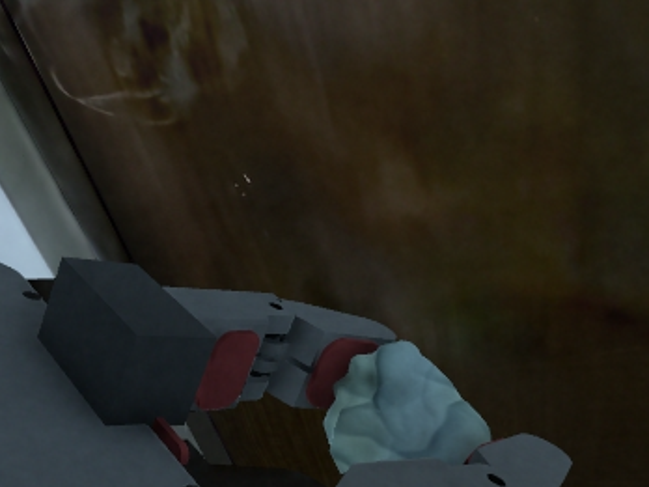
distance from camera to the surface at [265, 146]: 75.1 centimeters.
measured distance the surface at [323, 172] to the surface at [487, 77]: 17.6 centimeters.
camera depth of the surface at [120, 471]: 15.6 centimeters.
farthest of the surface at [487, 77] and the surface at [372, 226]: The surface at [372, 226].
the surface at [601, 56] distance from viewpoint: 67.6 centimeters.
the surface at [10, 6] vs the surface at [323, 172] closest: The surface at [10, 6].
